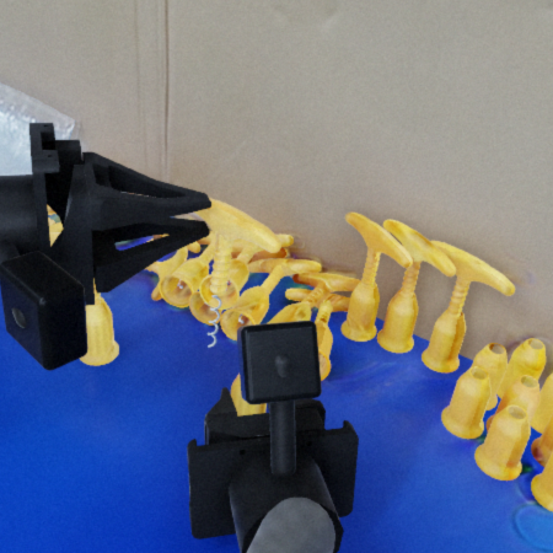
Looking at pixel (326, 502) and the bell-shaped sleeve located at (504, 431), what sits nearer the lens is pixel (326, 502).
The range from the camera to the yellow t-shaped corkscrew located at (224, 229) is 39.8 centimetres.
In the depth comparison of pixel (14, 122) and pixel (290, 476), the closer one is pixel (290, 476).
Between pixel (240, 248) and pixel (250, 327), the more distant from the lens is pixel (240, 248).
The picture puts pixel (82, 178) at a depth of 36.1 centimetres.
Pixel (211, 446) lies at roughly 37.3 centimetres from the camera.
